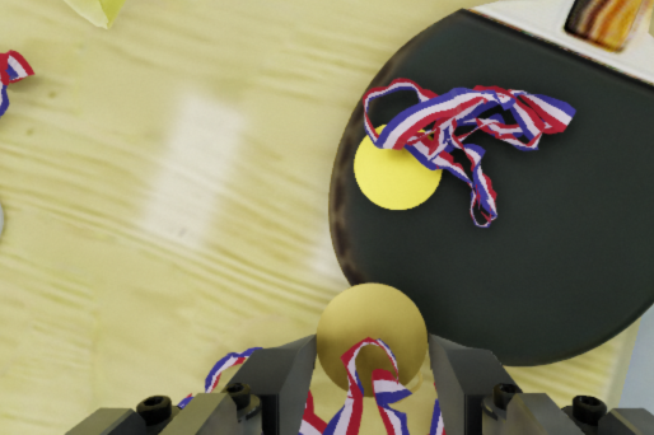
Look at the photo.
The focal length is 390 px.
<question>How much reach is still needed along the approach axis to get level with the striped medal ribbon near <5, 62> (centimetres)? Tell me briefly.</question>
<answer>Around 3.7 centimeters to go.</answer>
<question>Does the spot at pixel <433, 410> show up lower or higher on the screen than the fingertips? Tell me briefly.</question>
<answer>The spot at pixel <433, 410> is lower in the image.</answer>
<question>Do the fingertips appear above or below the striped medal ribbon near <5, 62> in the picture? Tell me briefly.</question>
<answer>In the picture, the fingertips are below the striped medal ribbon near <5, 62>.</answer>
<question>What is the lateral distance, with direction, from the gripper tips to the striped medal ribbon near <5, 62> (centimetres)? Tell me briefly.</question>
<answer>Just about 16.4 centimeters left.</answer>
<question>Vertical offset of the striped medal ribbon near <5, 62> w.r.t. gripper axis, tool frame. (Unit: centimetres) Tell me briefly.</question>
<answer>Roughly 11.1 centimeters up.</answer>
